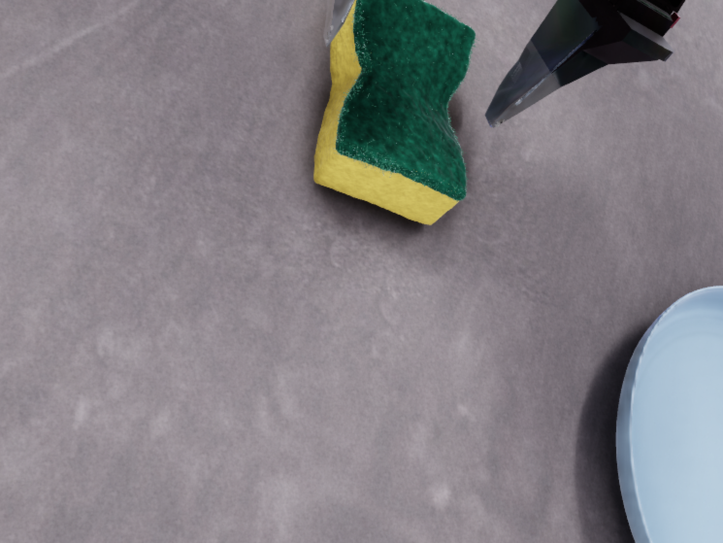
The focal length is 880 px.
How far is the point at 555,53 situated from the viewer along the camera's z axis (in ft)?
1.316

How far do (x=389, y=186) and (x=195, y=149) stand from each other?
8.6cm

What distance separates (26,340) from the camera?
0.998ft

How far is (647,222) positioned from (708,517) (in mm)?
159

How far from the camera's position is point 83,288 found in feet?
1.051

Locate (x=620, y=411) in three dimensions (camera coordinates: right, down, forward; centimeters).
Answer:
(12.3, 6.6, 42.4)

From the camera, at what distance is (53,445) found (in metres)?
0.300

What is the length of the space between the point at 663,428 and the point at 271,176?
9.43 inches

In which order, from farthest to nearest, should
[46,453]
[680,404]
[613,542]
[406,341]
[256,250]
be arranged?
[680,404]
[613,542]
[406,341]
[256,250]
[46,453]

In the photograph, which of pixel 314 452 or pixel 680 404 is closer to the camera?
pixel 314 452

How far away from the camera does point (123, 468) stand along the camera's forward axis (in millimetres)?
310

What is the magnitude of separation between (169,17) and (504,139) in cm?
18.4

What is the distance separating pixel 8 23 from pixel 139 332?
0.130 m

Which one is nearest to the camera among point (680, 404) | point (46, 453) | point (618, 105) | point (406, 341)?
point (46, 453)

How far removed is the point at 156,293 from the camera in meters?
0.335

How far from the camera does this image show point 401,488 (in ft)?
1.210

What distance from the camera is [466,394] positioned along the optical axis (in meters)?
0.400

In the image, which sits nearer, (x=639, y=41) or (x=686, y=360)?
(x=639, y=41)

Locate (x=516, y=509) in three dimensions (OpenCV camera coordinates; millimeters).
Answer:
(69, 106, 397)

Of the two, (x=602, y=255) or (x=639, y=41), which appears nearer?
(x=639, y=41)

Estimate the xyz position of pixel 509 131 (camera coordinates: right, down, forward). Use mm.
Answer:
(77, -73, 464)

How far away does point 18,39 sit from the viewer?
33.3cm

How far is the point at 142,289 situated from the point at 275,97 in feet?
0.368
